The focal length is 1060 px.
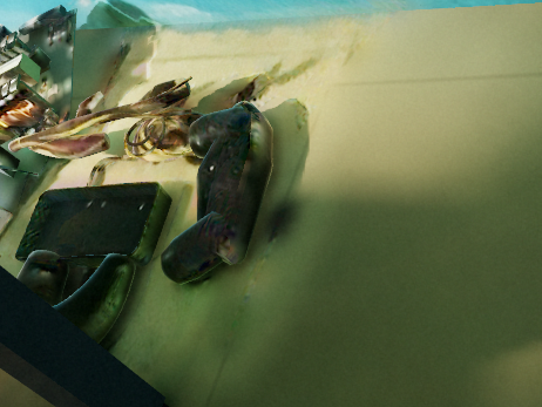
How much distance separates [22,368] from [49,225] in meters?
0.323

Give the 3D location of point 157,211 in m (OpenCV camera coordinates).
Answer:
(-0.102, 0.007, 0.951)

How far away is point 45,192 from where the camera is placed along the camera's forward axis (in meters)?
1.038

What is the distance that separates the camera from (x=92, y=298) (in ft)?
2.942

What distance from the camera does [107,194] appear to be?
1.003 metres

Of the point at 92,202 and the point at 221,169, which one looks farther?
the point at 92,202

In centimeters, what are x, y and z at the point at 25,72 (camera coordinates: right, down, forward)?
(-24.3, -13.0, 104.6)

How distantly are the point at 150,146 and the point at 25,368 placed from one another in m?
0.312

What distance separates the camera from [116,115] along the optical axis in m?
0.968

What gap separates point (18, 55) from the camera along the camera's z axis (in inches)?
41.56

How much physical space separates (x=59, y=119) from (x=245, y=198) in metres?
0.298

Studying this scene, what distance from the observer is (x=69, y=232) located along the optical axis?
39.71 inches

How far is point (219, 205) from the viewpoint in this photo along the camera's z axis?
2.893 feet

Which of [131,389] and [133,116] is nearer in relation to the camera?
[131,389]

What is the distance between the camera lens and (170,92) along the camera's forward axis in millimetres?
955

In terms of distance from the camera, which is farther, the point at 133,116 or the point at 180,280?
the point at 133,116

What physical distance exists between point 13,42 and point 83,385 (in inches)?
17.32
